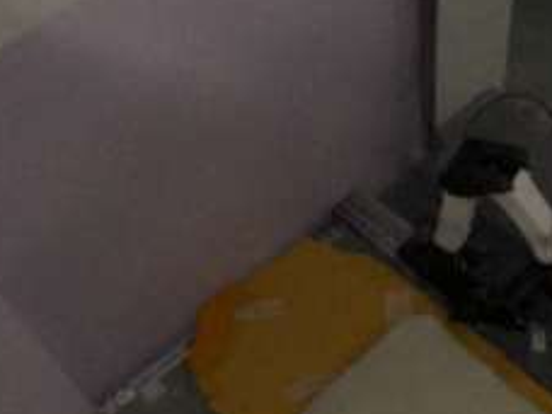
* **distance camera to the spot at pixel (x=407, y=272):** 1.69 metres
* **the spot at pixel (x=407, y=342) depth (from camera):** 1.50 metres
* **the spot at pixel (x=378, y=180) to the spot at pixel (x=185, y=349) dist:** 0.63 metres
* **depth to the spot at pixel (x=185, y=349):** 1.67 metres
